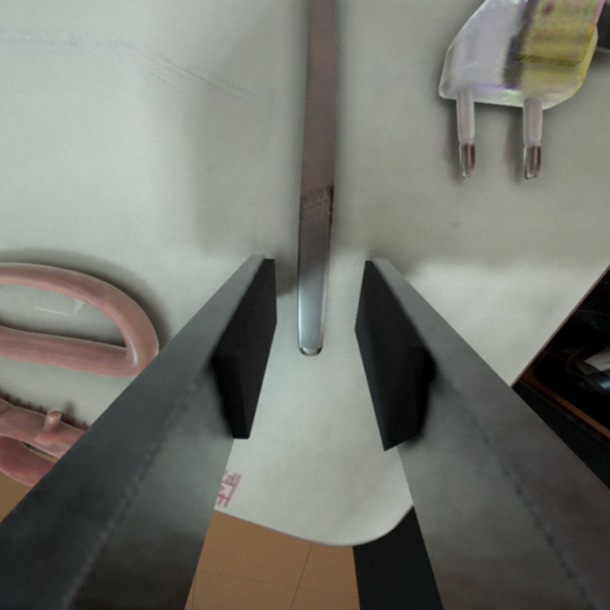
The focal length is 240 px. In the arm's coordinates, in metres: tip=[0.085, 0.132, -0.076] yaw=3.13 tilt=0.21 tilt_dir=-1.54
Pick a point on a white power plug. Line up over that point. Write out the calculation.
White power plug: at (480, 63)
Going straight down, the gripper lands at: (316, 286)
Error right in the picture: about 0.037 m
Error up in the picture: about 0.059 m
Picture right, in the arm's axes = (cos(yaw), sin(yaw)) = (cos(3.13), sin(3.13)) = (-1.000, 0.012)
Picture up, in the arm's axes = (-sin(yaw), cos(yaw)) = (-0.012, -1.000)
Move = error right * picture right + error up * picture up = 0.037 * (-1.000, 0.012) + 0.059 * (-0.012, -1.000) = (-0.038, -0.059) m
Goal = tip + move = (0.085, 0.132) + (-0.038, -0.059) = (0.047, 0.073) m
Distance to move = sqrt((-0.038)^2 + (-0.059)^2) = 0.070 m
Lined up before moving (within 0.02 m)? 0.070 >= 0.02, so no
